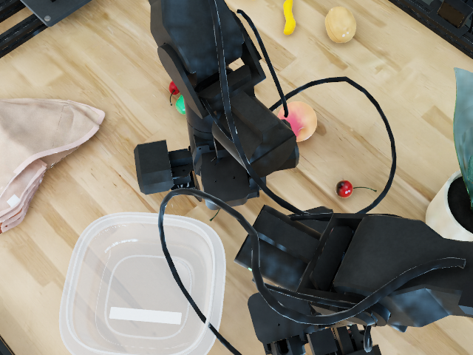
Does a 30 mm opening suffice to grasp the tan produce seen at (346, 26) across its width? Answer yes or no. -> no
